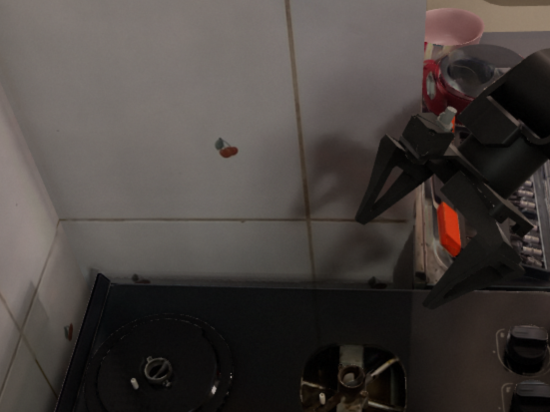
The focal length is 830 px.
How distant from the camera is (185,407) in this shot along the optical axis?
874 millimetres

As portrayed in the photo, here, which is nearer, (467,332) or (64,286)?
(467,332)

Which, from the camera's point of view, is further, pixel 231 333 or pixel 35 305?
pixel 35 305

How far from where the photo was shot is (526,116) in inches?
24.99

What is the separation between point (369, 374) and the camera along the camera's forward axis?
90.0 cm

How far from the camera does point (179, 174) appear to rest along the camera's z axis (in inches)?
40.04

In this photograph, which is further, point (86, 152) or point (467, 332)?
point (86, 152)

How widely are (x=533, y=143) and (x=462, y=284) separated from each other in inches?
4.86

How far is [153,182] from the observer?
1031 millimetres

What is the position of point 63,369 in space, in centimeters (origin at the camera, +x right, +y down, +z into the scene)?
(-28.5, 22.0, 111.6)

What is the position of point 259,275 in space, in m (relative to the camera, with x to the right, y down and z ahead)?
(-0.022, 0.098, 1.159)

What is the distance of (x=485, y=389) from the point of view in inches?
34.08

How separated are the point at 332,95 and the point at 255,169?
0.489 feet

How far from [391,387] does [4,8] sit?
1.938ft

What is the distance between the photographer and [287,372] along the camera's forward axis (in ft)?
2.955

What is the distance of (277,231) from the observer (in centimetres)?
108.6

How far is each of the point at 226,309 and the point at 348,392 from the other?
18.2 cm
